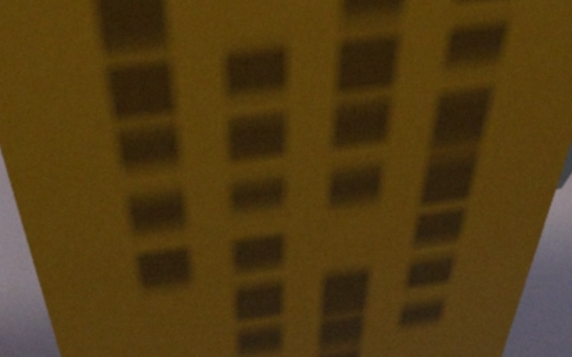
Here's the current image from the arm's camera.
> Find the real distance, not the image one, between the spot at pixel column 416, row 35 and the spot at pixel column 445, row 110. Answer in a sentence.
It's about 0.9 cm.
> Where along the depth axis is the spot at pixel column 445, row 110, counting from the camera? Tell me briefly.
Close to 7.3 cm.
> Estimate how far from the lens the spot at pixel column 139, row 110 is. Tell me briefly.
Roughly 6.7 cm from the viewpoint.
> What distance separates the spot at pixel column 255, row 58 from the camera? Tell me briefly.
Roughly 6.6 cm.
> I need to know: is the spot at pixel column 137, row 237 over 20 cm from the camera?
No
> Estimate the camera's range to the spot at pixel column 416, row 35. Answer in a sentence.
The camera is 6.7 cm from the spot at pixel column 416, row 35.
